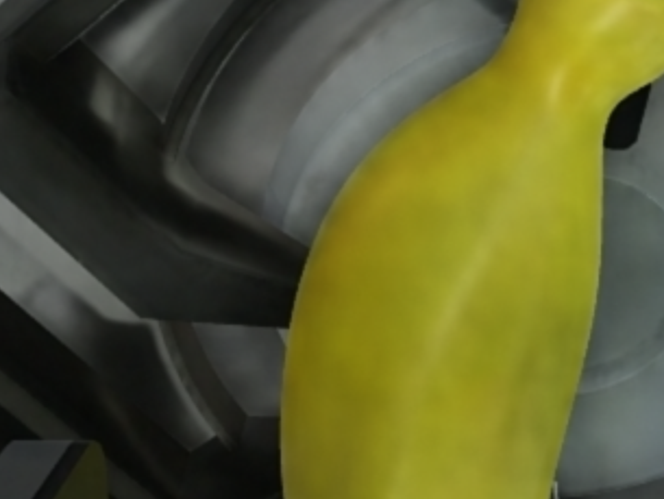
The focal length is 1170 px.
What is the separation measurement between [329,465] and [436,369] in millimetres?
17

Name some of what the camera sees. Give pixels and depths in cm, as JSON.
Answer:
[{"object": "yellow banana", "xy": [460, 432], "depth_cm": 10.4}]

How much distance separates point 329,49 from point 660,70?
0.047 m

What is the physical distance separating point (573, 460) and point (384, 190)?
0.071 metres

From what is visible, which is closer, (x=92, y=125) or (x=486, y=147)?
(x=486, y=147)

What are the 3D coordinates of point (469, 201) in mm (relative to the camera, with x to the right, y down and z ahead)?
(12, -4, 101)

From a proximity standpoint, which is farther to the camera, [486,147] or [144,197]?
[144,197]

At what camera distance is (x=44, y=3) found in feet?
0.417

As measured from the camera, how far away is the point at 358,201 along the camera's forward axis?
4.25 inches

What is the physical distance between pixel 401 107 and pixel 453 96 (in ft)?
0.091

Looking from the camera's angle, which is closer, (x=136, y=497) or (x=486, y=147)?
(x=486, y=147)

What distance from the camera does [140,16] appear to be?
138mm

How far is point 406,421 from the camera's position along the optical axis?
0.104m

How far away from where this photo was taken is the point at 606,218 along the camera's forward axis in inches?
5.65

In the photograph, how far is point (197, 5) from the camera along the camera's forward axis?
0.449 feet

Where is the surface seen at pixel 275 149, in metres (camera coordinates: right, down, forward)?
(-0.007, -0.013, 0.146)

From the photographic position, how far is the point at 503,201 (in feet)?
0.331

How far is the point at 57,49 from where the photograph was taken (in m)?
0.129
